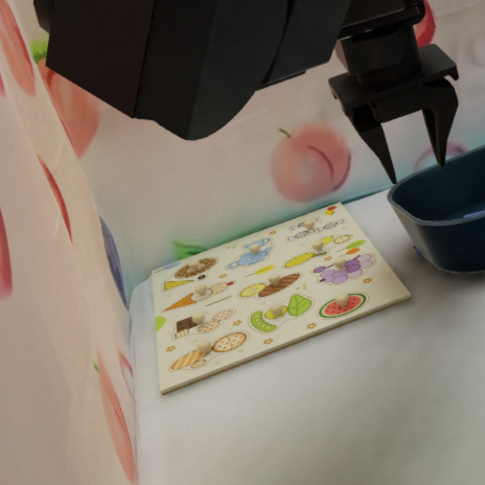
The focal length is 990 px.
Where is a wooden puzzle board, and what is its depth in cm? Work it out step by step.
Location: (390, 294)
Opposite edges: (155, 334), (375, 248)
Size in pixels = sqrt((375 - 155)**2 + (334 - 248)**2) = 236 px
Real size ~ 22.0 cm
Depth = focal length * real size / size in pixels = 990 * 22.0 / 236 = 92.3 cm
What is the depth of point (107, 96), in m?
0.507
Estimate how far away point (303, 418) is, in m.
0.709
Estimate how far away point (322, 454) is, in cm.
66.0
